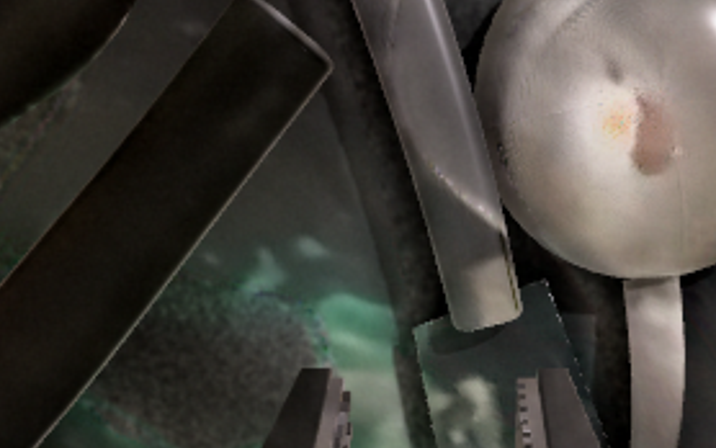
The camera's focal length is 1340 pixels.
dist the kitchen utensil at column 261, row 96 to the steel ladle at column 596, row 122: 3.1 inches
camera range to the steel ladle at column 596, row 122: 12.1 inches
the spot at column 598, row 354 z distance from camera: 13.3 inches
